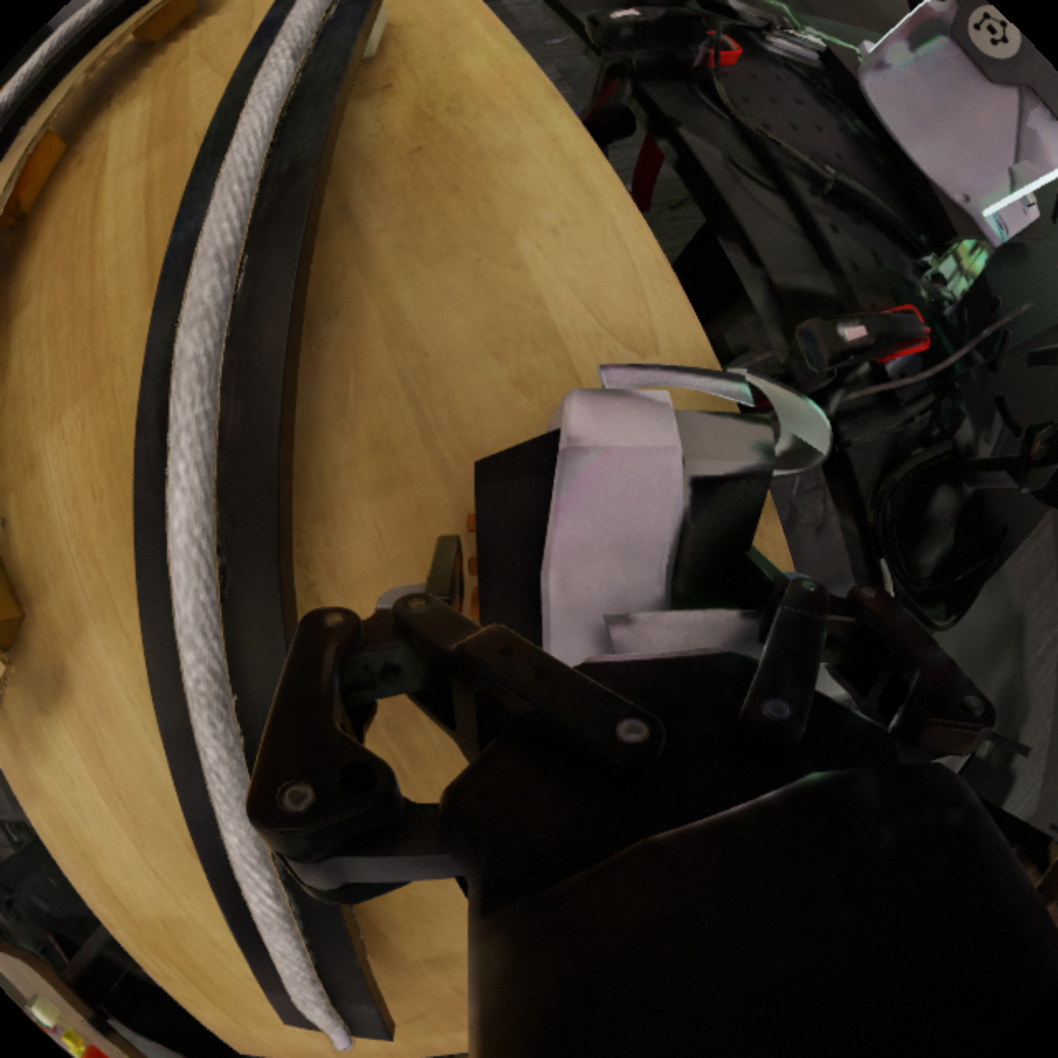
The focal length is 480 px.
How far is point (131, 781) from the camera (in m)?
0.197
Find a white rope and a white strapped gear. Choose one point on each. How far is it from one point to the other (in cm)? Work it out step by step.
White rope: at (194, 523), depth: about 13.3 cm
White strapped gear: at (691, 488), depth: about 13.5 cm
Difference in the image plane: about 15.8 cm
Depth difference = 13.5 - 13.3 = 0.2 cm
Total distance = sqrt(difference in the image plane^2 + depth difference^2) = sqrt(15.8^2 + 0.2^2) = 15.8 cm
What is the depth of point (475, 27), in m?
0.198
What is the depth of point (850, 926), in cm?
2.1
